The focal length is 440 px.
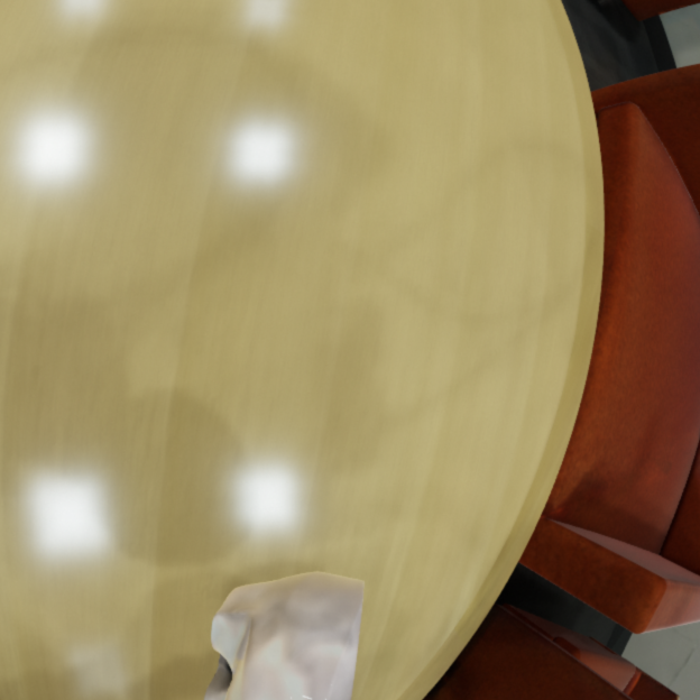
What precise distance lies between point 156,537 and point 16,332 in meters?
0.115

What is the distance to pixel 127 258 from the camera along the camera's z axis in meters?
0.168

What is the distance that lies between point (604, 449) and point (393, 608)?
0.446m

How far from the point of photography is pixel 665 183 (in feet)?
1.997

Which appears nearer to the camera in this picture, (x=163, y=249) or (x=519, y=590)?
(x=163, y=249)

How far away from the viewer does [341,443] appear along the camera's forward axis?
0.720 ft

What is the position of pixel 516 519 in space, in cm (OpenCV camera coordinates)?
(12.8, 12.0, 29.3)

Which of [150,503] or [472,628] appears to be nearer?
[150,503]

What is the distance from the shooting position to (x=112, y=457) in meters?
0.167

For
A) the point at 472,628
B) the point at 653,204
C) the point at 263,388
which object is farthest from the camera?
the point at 653,204

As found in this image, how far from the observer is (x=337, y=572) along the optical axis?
22.4 cm

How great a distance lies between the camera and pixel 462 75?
25.0cm

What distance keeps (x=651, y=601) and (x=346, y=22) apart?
0.559 m

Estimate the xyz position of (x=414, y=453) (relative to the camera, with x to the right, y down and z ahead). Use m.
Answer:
(0.037, 0.058, 0.242)

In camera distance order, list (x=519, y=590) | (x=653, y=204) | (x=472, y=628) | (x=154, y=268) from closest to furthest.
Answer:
(x=154, y=268)
(x=472, y=628)
(x=653, y=204)
(x=519, y=590)

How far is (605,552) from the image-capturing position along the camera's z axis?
0.413 m

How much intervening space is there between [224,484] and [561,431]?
25.2cm

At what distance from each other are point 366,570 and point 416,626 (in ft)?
0.249

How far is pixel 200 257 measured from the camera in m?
0.182

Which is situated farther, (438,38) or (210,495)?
(438,38)

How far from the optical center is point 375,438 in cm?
22.9

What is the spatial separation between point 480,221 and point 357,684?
316 mm

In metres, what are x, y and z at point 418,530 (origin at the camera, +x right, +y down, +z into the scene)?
(0.044, 0.107, 0.249)
